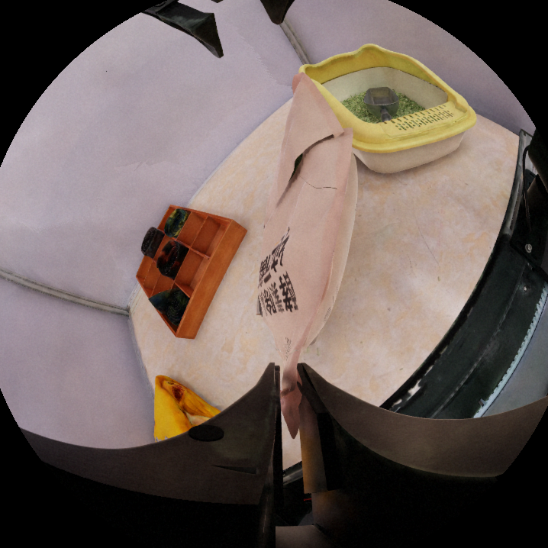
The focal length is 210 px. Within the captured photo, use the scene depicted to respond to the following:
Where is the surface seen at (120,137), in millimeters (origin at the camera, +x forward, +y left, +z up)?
(360, 419, 373)

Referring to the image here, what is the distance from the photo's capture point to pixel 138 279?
555 mm

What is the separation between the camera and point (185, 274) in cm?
44.4

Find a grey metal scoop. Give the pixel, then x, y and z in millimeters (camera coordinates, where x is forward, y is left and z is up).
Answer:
[377, 101], at (330, -247, 419)

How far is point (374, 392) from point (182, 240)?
1.712 ft

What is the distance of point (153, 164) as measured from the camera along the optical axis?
0.481 meters

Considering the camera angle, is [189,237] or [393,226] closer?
[393,226]

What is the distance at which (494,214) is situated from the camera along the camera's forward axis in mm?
180

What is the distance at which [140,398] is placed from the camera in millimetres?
446

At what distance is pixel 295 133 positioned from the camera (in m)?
0.138

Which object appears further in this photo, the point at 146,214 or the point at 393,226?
the point at 146,214

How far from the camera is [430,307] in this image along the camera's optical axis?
217 mm

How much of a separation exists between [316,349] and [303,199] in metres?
0.231

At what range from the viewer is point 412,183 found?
0.891 ft

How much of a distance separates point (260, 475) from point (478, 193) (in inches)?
16.49

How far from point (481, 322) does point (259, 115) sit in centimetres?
80.5

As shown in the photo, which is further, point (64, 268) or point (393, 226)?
point (64, 268)

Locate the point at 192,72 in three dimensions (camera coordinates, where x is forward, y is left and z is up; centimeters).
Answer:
(35.0, 23.4, 57.4)
